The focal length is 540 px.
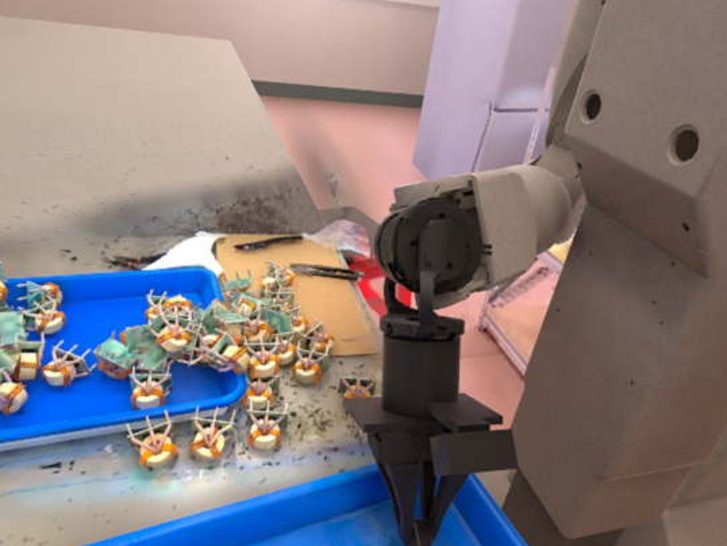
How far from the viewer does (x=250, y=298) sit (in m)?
0.61

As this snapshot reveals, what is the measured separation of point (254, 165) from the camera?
1119mm

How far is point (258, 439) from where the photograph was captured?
1.557 feet

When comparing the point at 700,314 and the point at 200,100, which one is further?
the point at 200,100

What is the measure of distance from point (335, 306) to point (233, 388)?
8.43 inches

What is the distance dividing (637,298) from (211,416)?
1.447 feet

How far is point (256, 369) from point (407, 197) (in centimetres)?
24.1

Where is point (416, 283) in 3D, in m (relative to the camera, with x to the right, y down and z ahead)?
(0.036, 0.007, 0.366)

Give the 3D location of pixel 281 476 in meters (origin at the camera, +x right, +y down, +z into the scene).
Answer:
(-0.070, 0.173, 0.461)

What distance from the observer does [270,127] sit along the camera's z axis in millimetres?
1374

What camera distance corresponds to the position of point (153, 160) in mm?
1071

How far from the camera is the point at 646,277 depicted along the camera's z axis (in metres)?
0.55

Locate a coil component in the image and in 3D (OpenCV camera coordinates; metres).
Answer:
[258,360], at (-0.103, 0.086, 0.535)

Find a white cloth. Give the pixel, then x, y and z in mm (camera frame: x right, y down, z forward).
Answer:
(179, 254), at (-246, -24, 726)

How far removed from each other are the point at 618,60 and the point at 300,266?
17.98 inches

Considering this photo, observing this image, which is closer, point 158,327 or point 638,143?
point 638,143

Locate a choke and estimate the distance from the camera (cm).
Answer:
(8, 396), 46.6 cm

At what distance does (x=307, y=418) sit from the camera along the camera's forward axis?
0.52 meters

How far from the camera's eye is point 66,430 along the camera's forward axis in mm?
437

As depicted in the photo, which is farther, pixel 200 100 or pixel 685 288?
pixel 200 100
